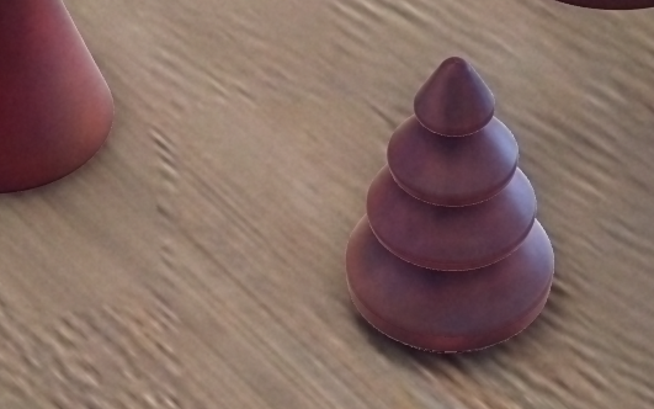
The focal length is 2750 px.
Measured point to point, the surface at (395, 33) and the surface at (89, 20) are 5.7 centimeters apart.
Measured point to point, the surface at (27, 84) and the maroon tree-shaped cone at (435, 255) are 8.2 centimeters apart.
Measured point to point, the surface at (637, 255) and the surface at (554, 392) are 3.5 centimeters apart.
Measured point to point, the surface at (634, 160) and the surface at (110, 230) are 9.3 centimeters apart.
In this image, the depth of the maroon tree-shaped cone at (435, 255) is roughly 43.7 centimeters.
